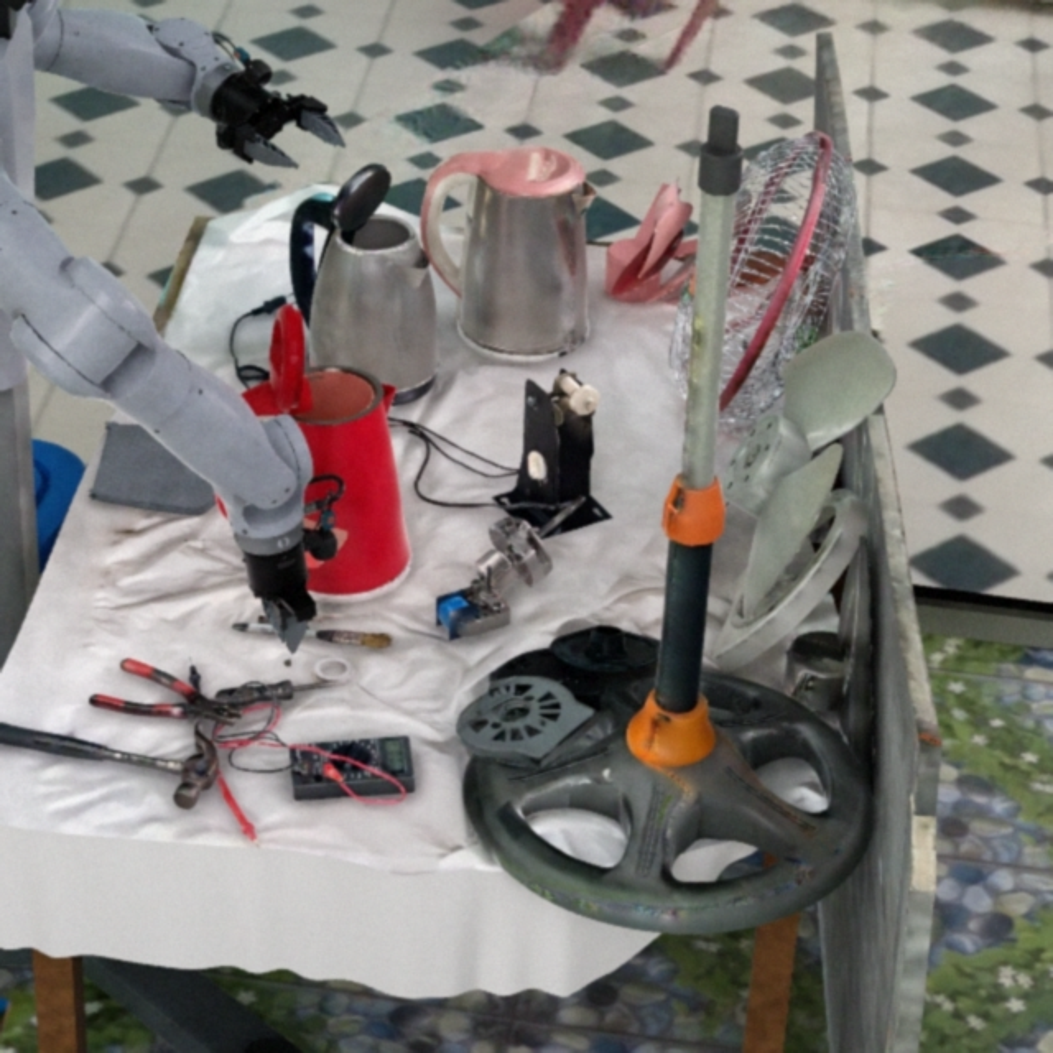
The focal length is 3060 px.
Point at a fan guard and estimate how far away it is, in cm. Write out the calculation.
Pixel: (790, 155)
Opposite edges: (780, 396), (801, 136)
Size in pixels = √((801 − 780)² + (396 − 136)²) = 261 px
Actual size ≈ 33.7 cm
Distance from the camera = focal length × actual size ÷ size in pixels = 3060 × 33.7 ÷ 261 = 395.1 cm
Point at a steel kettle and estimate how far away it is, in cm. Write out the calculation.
Pixel: (533, 293)
Opposite edges: (500, 358), (510, 146)
Size in pixels = √((510 − 500)² + (358 − 146)²) = 212 px
Actual size ≈ 27.3 cm
Distance from the camera = focal length × actual size ÷ size in pixels = 3060 × 27.3 ÷ 212 = 394.0 cm
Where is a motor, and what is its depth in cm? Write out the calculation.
Pixel: (463, 611)
Opposite edges: (436, 622), (501, 593)
Size in pixels = √((501 − 436)² + (622 − 593)²) = 71 px
Actual size ≈ 8.1 cm
Distance from the camera = focal length × actual size ÷ size in pixels = 3060 × 8.1 ÷ 71 = 349.1 cm
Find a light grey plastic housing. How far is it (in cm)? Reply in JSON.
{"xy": [757, 630], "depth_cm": 333.9}
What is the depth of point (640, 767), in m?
3.161
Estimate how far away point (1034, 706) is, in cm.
449.1
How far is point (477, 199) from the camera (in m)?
3.904
